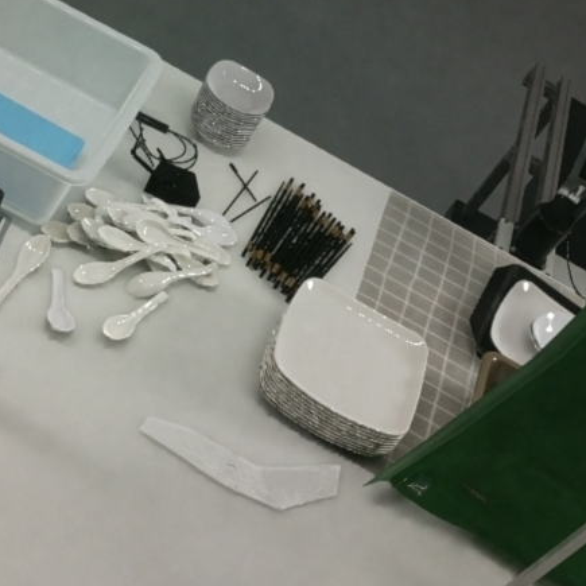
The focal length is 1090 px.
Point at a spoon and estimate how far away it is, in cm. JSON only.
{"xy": [124, 322], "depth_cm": 164.1}
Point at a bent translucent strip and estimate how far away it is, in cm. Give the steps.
Location: (216, 462)
Edge pixels: (172, 451), (336, 495)
Size in the image = √((336 − 172)² + (495 − 451)²) = 170 px
Actual size ≈ 25.2 cm
Depth = focal length × actual size / size in the image = 1090 × 25.2 / 170 = 161.6 cm
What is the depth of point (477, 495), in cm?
154.9
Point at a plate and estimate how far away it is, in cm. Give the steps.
Location: (341, 360)
Edge pixels: (283, 320), (418, 397)
Size in the image = √((418 − 283)² + (397 − 320)²) = 155 px
Actual size ≈ 23.8 cm
Depth = focal length × actual size / size in the image = 1090 × 23.8 / 155 = 167.4 cm
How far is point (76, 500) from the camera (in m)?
1.418
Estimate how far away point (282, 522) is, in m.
1.512
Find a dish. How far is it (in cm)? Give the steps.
Location: (232, 86)
Edge pixels: (208, 71), (269, 107)
Size in the image = √((269 − 208)² + (107 − 71)²) = 71 px
Actual size ≈ 12.6 cm
Depth = focal length × actual size / size in the image = 1090 × 12.6 / 71 = 193.4 cm
